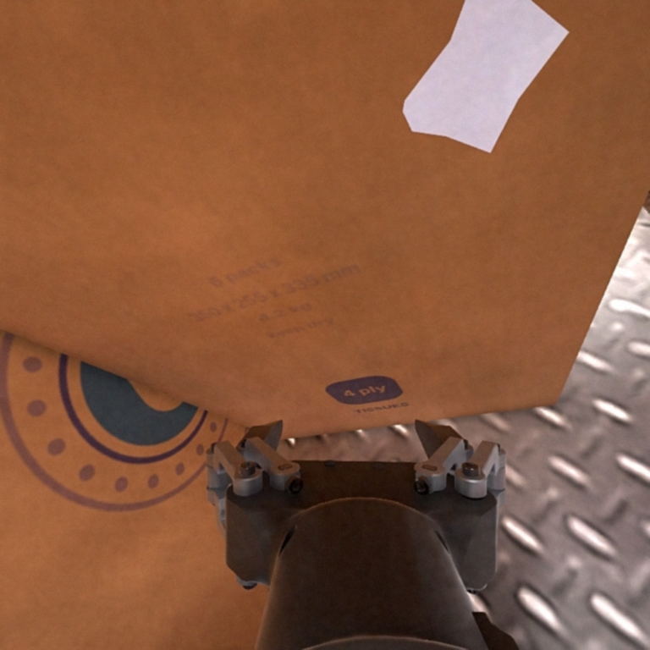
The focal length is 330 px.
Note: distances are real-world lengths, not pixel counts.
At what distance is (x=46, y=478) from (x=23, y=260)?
0.373ft

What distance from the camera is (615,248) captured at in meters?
0.12

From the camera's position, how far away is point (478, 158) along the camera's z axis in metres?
0.09

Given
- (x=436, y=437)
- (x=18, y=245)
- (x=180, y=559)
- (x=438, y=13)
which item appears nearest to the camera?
(x=438, y=13)

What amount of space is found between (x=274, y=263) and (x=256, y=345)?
0.07 metres

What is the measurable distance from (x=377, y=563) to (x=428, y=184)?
0.10 metres

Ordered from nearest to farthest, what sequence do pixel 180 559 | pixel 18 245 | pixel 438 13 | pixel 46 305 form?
pixel 438 13 → pixel 18 245 → pixel 46 305 → pixel 180 559

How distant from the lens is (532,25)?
6.5cm

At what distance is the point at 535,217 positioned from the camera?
105mm

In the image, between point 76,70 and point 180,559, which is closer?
point 76,70

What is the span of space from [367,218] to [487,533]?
10.6 centimetres

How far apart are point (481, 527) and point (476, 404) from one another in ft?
0.59

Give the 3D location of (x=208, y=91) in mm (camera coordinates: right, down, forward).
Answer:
(-26, -53, 74)

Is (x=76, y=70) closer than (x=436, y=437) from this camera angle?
Yes

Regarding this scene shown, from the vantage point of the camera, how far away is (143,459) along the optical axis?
8.33 inches

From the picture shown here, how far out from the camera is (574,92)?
0.07 m

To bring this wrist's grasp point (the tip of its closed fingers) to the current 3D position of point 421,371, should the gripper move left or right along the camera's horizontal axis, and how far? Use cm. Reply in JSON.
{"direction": "right", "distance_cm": 4.5}

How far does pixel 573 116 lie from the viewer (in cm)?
7.9

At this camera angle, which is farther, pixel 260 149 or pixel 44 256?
pixel 44 256

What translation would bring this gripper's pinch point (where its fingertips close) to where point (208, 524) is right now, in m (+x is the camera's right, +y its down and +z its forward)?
(-0.104, 0.084, 0.018)

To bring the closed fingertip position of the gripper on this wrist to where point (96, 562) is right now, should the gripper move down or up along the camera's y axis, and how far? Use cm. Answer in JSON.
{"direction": "down", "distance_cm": 6.0}

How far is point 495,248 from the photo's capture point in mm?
116

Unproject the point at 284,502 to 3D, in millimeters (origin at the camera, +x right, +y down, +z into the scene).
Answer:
(-13, 58, 106)

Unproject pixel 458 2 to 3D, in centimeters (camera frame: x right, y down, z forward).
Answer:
(2.5, -6.1, 6.2)

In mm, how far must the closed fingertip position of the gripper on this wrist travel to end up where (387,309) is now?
110

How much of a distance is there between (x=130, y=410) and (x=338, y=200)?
196 mm

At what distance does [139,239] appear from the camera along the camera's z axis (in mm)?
111
